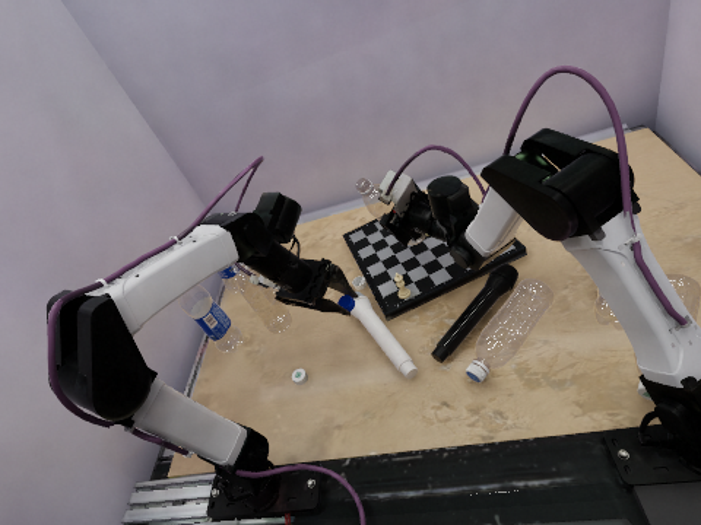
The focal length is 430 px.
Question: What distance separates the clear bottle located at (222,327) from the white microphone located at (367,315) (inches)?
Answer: 12.5 inches

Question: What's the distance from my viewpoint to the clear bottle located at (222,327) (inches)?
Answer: 36.3 inches

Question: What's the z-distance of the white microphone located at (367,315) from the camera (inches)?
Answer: 34.1 inches

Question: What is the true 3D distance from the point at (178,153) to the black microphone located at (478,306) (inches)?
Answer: 34.8 inches

